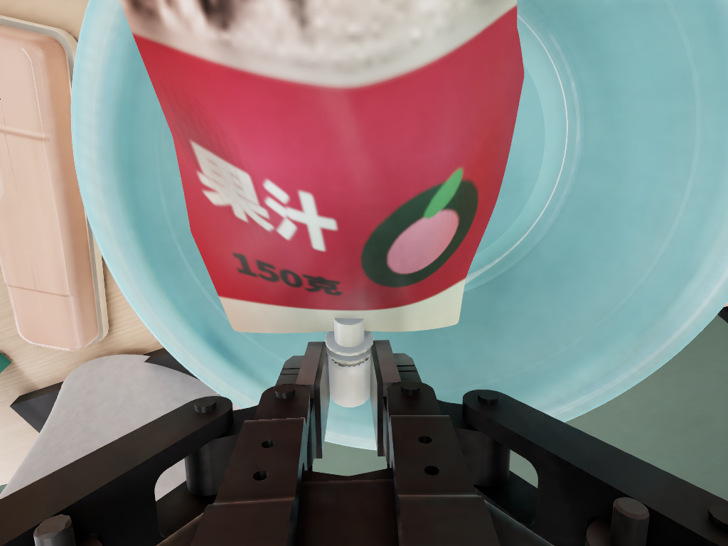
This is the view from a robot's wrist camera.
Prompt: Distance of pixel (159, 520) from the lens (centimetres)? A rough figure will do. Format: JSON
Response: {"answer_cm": 10}

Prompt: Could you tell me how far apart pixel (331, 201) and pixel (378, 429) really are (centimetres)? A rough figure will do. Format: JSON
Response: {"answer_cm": 6}

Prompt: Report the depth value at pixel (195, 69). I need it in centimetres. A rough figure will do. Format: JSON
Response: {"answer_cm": 10}

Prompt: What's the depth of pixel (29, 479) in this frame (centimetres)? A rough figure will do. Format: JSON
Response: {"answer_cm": 24}

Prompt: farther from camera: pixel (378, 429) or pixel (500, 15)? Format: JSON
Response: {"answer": "pixel (378, 429)"}

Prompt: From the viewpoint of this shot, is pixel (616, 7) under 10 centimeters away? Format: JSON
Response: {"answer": false}

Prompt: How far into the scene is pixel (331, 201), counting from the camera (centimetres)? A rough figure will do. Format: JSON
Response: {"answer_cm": 11}

